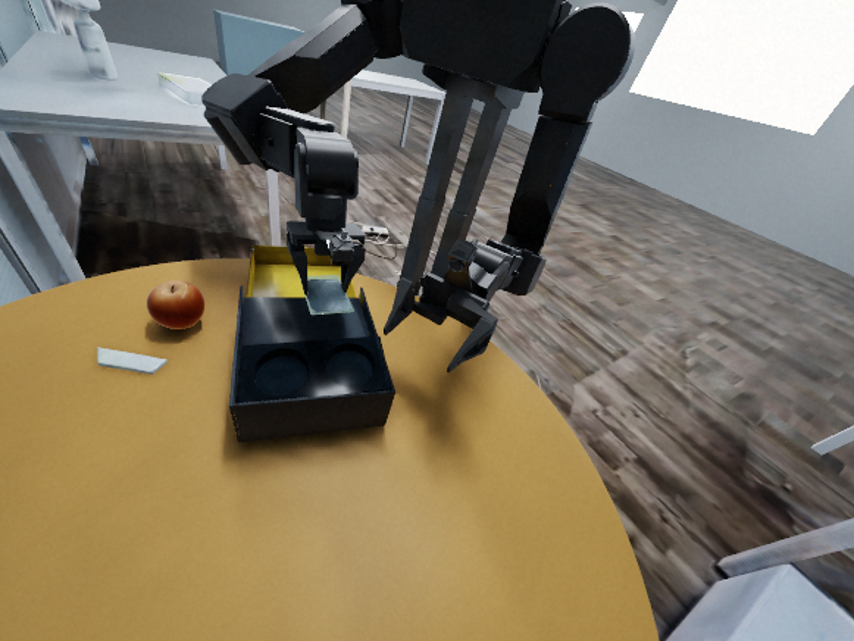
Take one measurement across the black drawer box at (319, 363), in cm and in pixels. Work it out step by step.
Physical size: about 20.8 cm
Opposite edges: (232, 363), (386, 363)
Size in the image = 386 - 232 = 154 px
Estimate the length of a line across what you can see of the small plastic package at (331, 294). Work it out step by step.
Physical size: about 6.5 cm
Opposite edges: (305, 296), (346, 293)
Size in the image = sqrt((346 - 305)^2 + (296 - 293)^2) = 41 px
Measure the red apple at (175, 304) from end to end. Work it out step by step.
Physical size: about 7.8 cm
Opposite edges: (175, 280), (175, 329)
Size in the image = 329 - 280 = 49 px
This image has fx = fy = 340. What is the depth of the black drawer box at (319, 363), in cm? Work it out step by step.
Distance from the camera = focal length * physical size / size in the image = 340 * 20.8 / 154 = 45.9 cm
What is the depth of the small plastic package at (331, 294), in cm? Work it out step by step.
Distance from the camera = focal length * physical size / size in the image = 340 * 6.5 / 41 = 53.9 cm
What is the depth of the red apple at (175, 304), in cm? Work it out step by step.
Distance from the camera = focal length * physical size / size in the image = 340 * 7.8 / 49 = 54.1 cm
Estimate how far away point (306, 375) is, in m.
0.464
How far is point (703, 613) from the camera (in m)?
1.046
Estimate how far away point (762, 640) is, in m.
0.844
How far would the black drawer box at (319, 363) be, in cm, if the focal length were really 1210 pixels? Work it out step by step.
Distance from the camera = focal length * physical size / size in the image = 1210 * 20.8 / 154 = 163.4 cm
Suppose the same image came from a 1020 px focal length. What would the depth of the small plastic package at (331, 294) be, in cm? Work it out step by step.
Distance from the camera = focal length * physical size / size in the image = 1020 * 6.5 / 41 = 161.7 cm
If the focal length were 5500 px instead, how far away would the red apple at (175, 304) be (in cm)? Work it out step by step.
Distance from the camera = focal length * physical size / size in the image = 5500 * 7.8 / 49 = 875.5 cm
